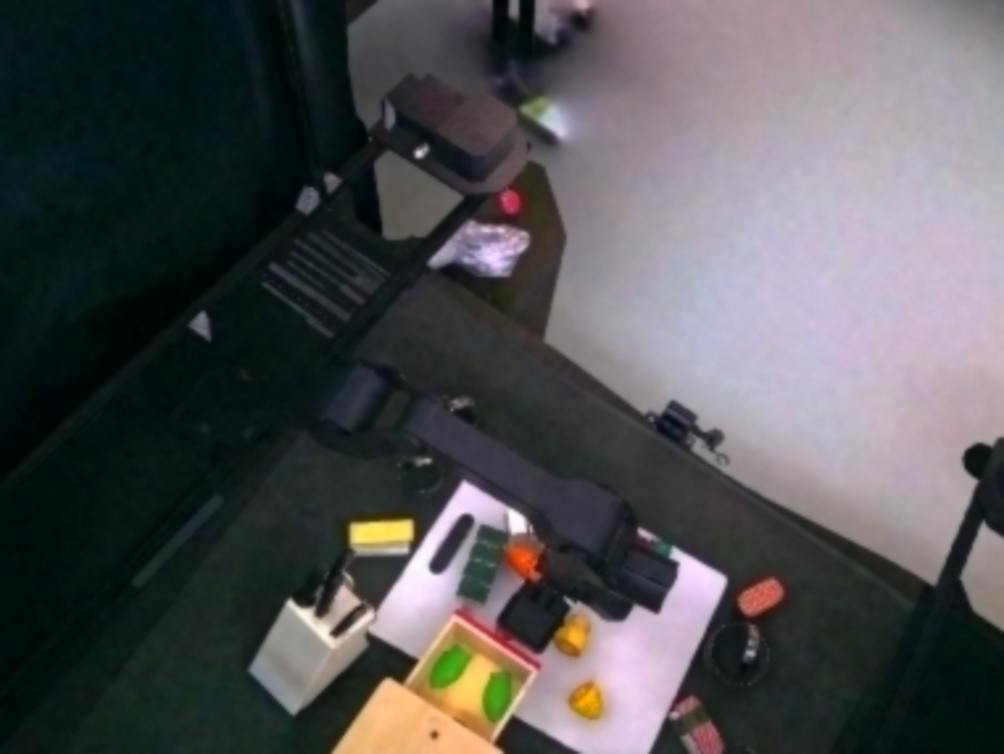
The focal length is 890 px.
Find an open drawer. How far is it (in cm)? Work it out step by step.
Location: (478, 639)
Edge pixels: (432, 646), (519, 702)
Size in pixels = sqrt((519 - 432)^2 + (702 - 646)^2) = 103 px
True size: about 11.4 cm
Distance = focal length * true size / size in pixels = 890 * 11.4 / 103 = 98.5 cm
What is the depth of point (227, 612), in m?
1.028
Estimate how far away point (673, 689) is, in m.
1.083
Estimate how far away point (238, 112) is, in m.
1.020
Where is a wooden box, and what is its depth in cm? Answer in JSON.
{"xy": [388, 752], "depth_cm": 90.1}
